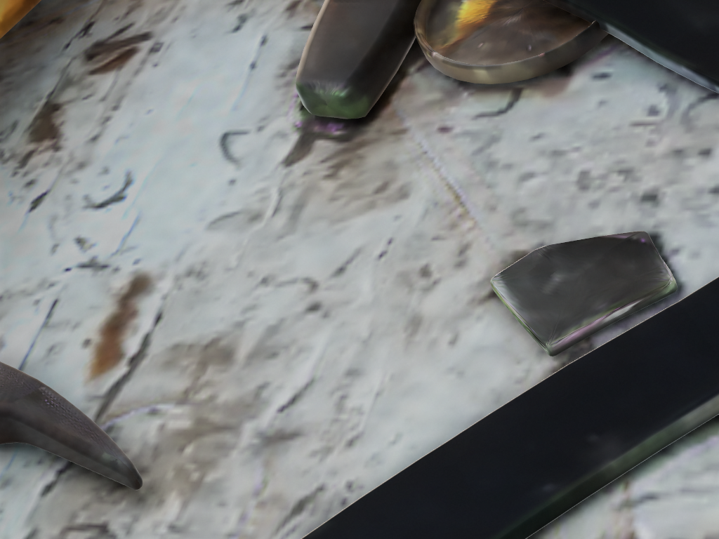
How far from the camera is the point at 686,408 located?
0.492 metres

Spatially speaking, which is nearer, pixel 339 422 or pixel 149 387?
pixel 339 422

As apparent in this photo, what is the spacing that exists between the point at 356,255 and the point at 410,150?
4.5 cm

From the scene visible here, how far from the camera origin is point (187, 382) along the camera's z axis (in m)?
0.569

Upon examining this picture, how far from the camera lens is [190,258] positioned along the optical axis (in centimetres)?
60.7

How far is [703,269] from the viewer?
20.96 inches

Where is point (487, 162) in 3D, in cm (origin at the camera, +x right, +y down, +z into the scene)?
(3.9, -3.2, 59.3)

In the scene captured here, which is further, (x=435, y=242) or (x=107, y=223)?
(x=107, y=223)

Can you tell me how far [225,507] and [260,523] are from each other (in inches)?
0.52

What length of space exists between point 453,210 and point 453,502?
0.115 metres

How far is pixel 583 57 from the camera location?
0.612 metres

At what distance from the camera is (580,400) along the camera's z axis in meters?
0.505

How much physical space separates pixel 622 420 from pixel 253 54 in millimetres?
233

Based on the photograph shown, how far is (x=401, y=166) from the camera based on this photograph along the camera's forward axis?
60.5 cm

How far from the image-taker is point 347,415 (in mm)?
538

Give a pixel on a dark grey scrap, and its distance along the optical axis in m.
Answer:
(587, 274), 0.539 m

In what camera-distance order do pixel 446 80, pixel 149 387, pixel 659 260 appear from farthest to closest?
pixel 446 80 > pixel 149 387 > pixel 659 260

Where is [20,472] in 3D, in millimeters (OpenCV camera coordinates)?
(-98, 58, 565)
